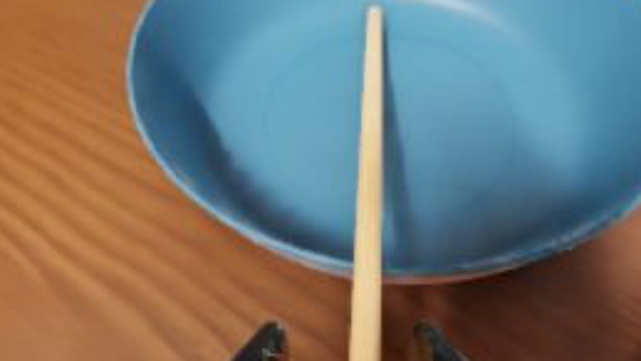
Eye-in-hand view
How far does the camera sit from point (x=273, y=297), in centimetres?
Point (x=273, y=297) sits about 16.5 centimetres away.
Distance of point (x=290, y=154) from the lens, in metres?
About 0.199 metres.
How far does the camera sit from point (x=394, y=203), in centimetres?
Approximately 18.2 centimetres.
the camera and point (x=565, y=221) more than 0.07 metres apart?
yes
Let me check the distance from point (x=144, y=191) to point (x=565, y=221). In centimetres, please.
16.9 centimetres
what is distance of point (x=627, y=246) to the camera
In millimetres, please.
It's about 170 millimetres away.
